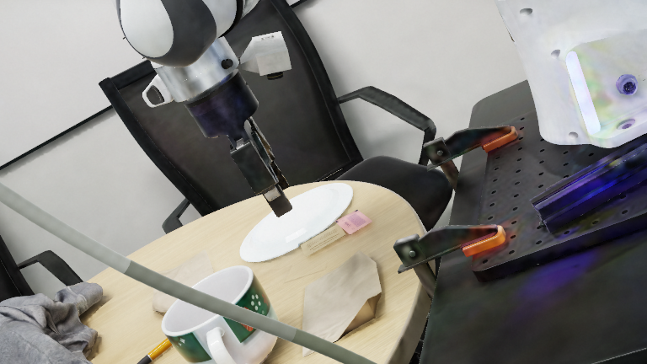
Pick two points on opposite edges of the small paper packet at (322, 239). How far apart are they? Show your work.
Actual span ~ 6.1 cm
Edges: (302, 251), (341, 229)
Apparent span = sqrt((341 - 302)**2 + (251 - 229)**2) = 45 px
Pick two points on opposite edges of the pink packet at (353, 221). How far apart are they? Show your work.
Actual span ~ 3.5 cm
Edges: (342, 228), (364, 215)
Apparent span = sqrt((364 - 342)**2 + (228 - 215)**2) = 26 px
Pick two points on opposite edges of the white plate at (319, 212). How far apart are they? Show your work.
Actual span ~ 18.7 cm
Edges: (241, 258), (349, 186)
Apparent span = sqrt((349 - 241)**2 + (258 - 186)**2) = 130 px
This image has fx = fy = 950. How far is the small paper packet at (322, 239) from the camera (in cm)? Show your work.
Distance from the camera = focal length * actual span / apparent span = 950 * 6.1 / 45 = 128.8 cm
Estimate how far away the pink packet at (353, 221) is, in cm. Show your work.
Distance from the camera = focal length * actual span / apparent span = 950 * 3.5 / 26 = 127.9 cm
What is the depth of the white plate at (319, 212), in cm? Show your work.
Distance from the camera = focal length * actual span / apparent span = 950 * 18.7 / 130 = 136.7 cm
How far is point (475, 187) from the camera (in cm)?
100.6
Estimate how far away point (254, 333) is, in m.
1.03
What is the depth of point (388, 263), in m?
1.11
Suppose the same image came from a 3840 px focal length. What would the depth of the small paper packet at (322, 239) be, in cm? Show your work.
Distance from the camera = focal length * actual span / apparent span = 3840 * 6.1 / 45 = 520.5 cm
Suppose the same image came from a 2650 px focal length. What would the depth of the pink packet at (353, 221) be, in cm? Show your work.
Distance from the camera = focal length * actual span / apparent span = 2650 * 3.5 / 26 = 356.7 cm
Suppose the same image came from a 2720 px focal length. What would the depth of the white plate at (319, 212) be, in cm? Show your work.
Distance from the camera = focal length * actual span / apparent span = 2720 * 18.7 / 130 = 391.3 cm
